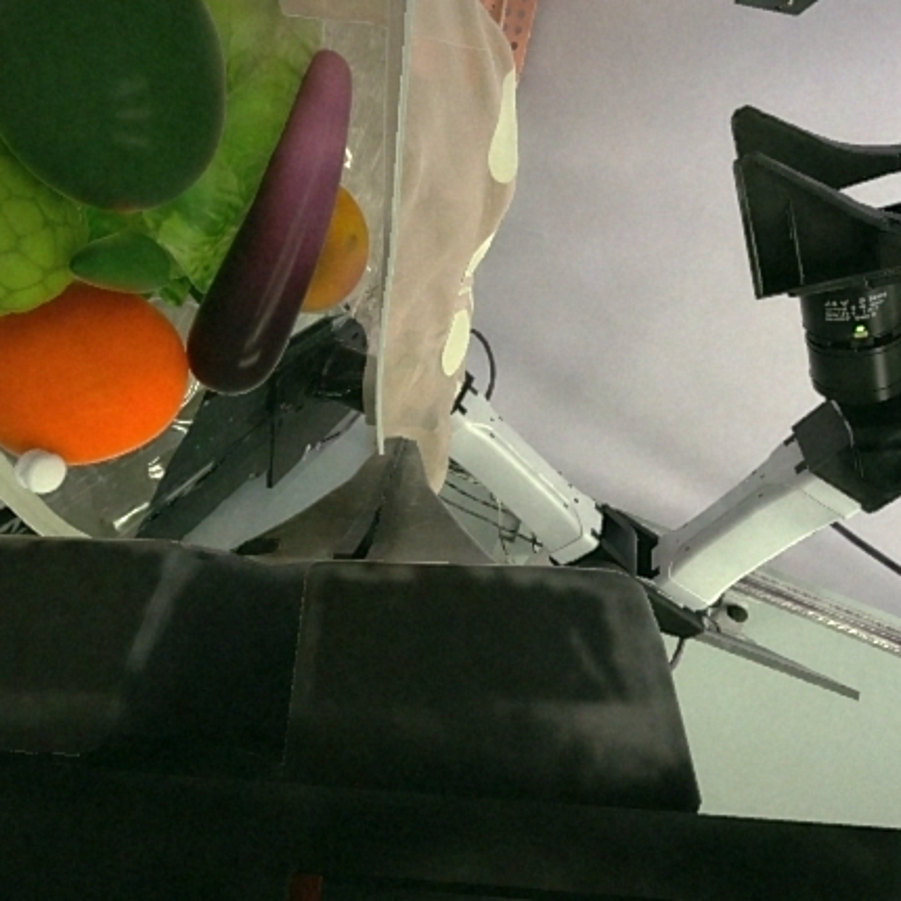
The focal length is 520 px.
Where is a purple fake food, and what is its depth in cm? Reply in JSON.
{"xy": [290, 252], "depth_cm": 22.8}
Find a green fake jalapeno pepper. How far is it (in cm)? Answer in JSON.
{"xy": [133, 256], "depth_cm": 18.8}
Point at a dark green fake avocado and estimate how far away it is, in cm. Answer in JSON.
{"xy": [66, 95], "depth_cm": 13.4}
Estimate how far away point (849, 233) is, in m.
0.285
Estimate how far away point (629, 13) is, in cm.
57.7
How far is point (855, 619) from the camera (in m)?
0.730
